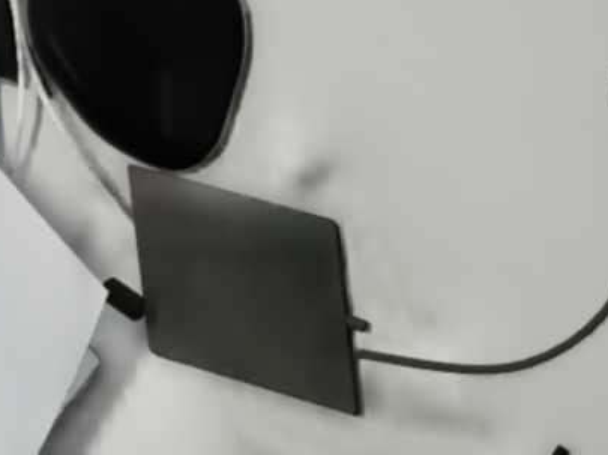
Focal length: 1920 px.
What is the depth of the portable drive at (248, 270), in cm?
96.0
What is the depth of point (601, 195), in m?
0.901
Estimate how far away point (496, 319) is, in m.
0.901
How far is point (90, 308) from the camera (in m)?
0.924
